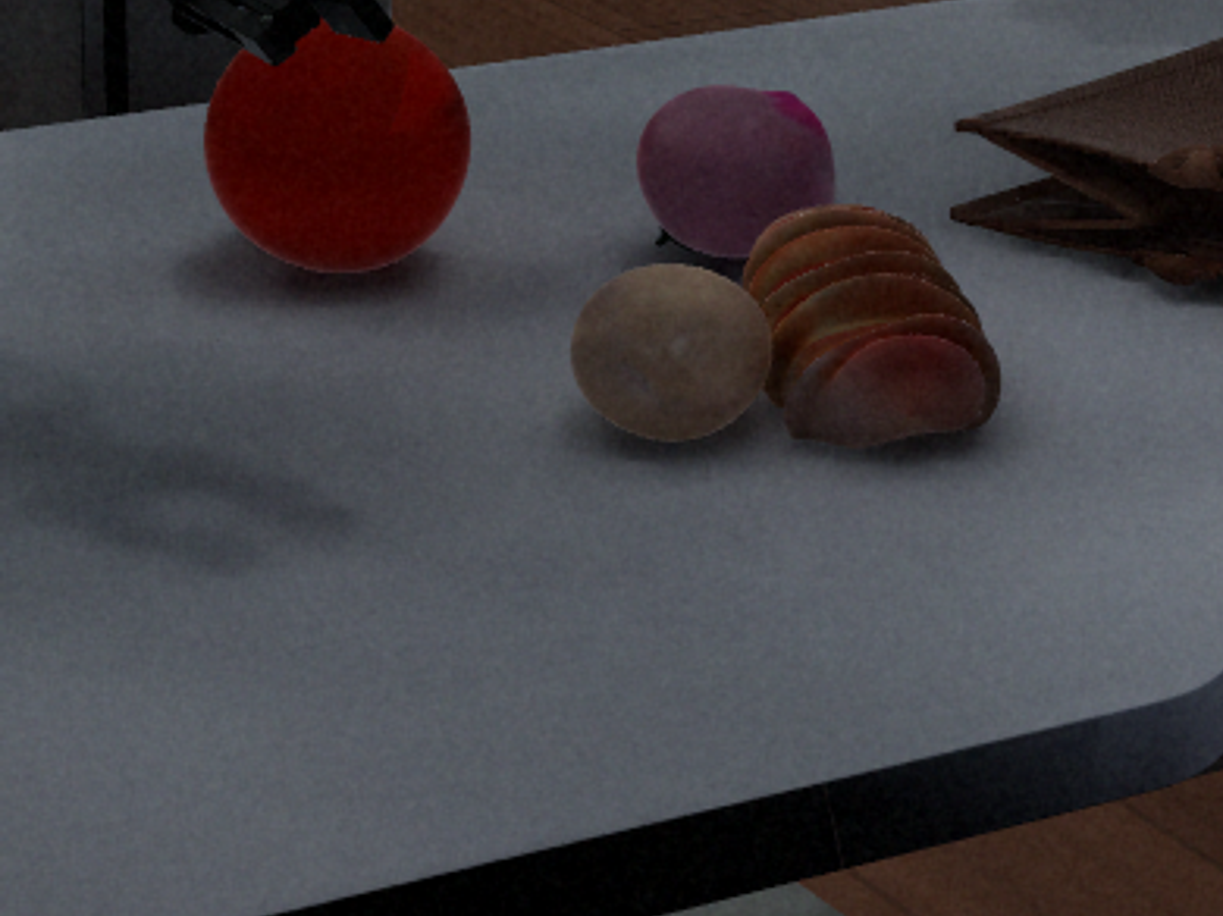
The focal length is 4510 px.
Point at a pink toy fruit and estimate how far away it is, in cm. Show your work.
Position in the image: (732, 164)
Opposite edges: (637, 170), (833, 170)
Span in the image = 833 − 637 = 196 px
Physical span ≈ 6.4 cm
Distance = focal length × physical span ÷ span in the image = 4510 × 6.4 ÷ 196 = 147.3 cm
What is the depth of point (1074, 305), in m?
1.440
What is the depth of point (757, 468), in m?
1.293
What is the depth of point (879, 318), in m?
1.331
